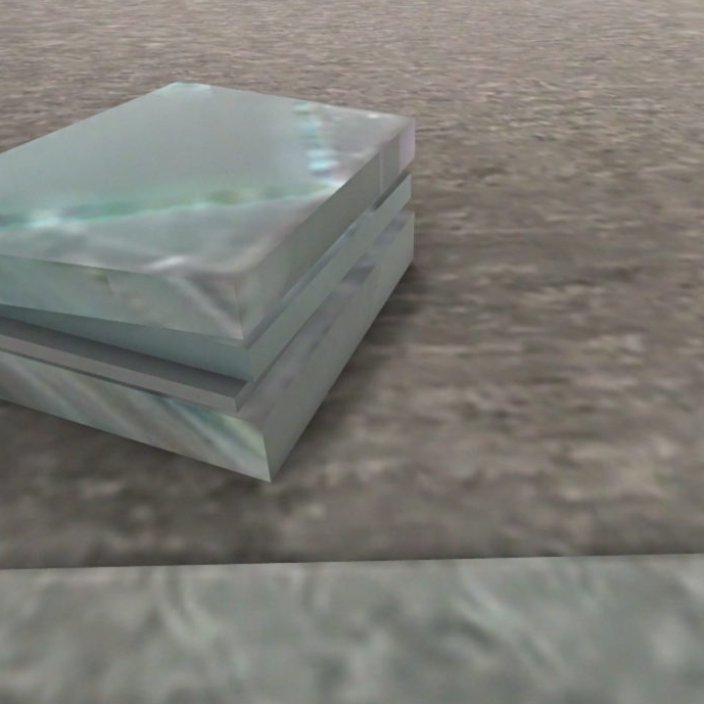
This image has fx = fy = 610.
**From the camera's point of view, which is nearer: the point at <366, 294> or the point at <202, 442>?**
point at <202, 442>

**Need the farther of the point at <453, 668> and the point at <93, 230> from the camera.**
point at <93, 230>

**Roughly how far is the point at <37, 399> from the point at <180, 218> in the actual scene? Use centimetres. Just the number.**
3.8

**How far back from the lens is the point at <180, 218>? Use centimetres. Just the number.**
9.1

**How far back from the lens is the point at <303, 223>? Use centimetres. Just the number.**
9.1

